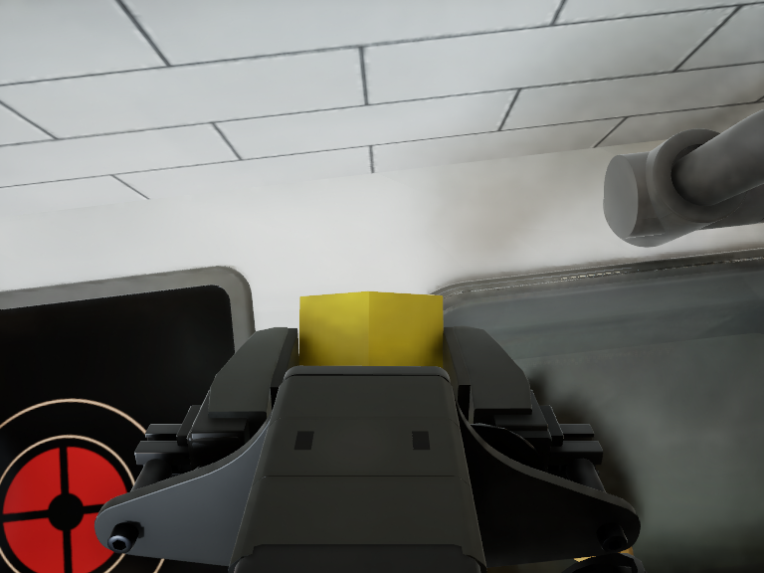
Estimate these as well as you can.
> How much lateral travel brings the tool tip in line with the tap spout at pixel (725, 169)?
Estimate: 10.8 cm to the right.
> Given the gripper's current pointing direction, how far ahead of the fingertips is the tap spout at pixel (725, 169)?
It's 3.5 cm.
